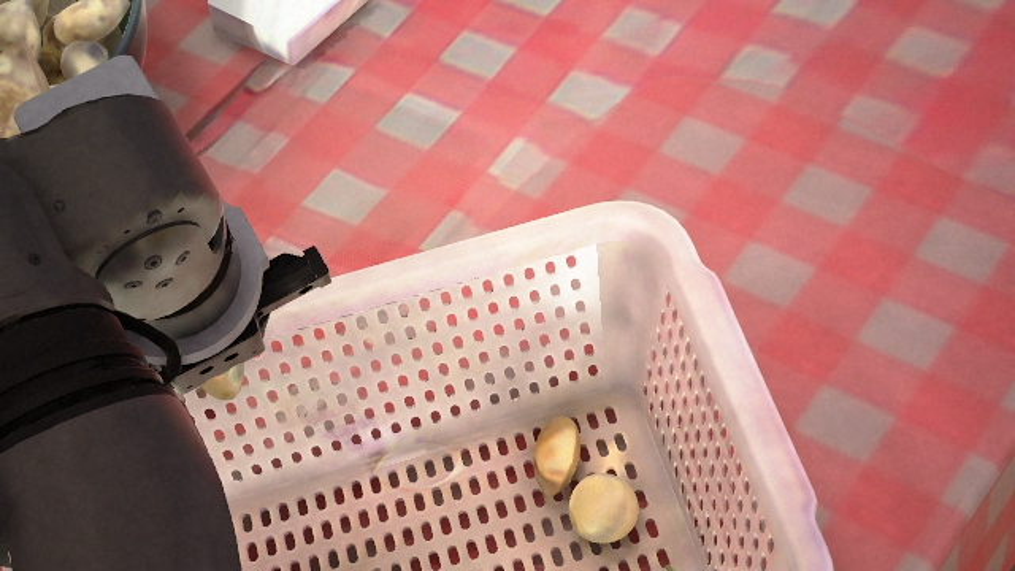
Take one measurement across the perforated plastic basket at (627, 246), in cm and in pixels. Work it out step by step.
True size ≈ 23.3 cm
Edge pixels: (247, 385), (766, 385)
Size in pixels = 766 - 247 = 519 px
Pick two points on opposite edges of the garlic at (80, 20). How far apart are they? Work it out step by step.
True size ≈ 3.6 cm
Edge pixels: (54, 24), (123, 16)
Size in pixels = √((123 - 54)² + (24 - 16)²) = 69 px
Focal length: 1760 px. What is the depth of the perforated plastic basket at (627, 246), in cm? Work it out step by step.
Depth = focal length · true size / size in pixels = 1760 · 23.3 / 519 = 79.0 cm
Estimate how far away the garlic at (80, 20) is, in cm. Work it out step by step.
Depth = focal length · true size / size in pixels = 1760 · 3.6 / 69 = 91.8 cm
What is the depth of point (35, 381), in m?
0.483
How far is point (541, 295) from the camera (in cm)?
79.0
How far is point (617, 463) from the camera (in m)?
0.799
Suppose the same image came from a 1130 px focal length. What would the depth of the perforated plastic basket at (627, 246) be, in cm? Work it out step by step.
Depth = focal length · true size / size in pixels = 1130 · 23.3 / 519 = 50.7 cm
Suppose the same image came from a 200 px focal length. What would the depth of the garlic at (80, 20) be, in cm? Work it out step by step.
Depth = focal length · true size / size in pixels = 200 · 3.6 / 69 = 10.4 cm
